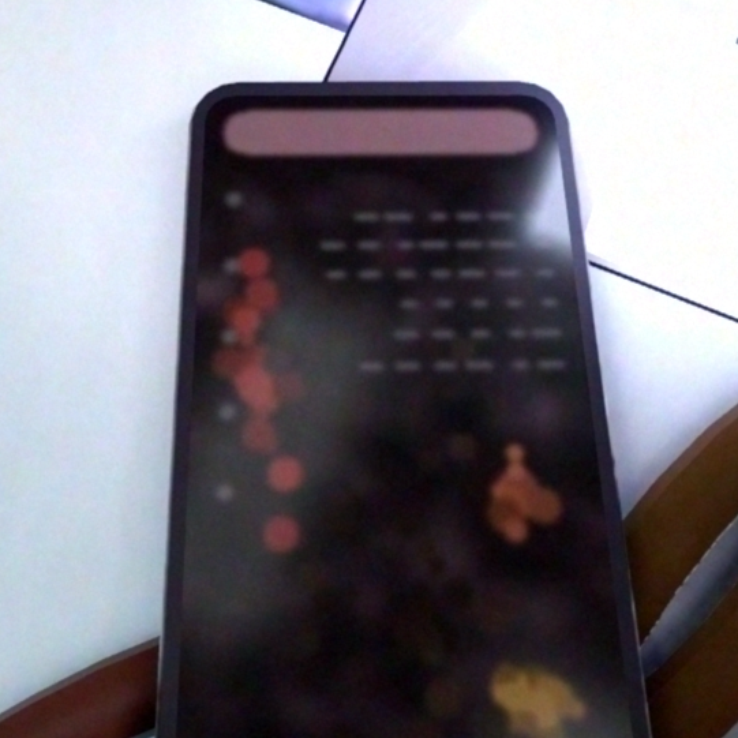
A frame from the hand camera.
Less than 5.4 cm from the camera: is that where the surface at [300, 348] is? no
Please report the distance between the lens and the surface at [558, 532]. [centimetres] 12.5
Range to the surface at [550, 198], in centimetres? 14.7
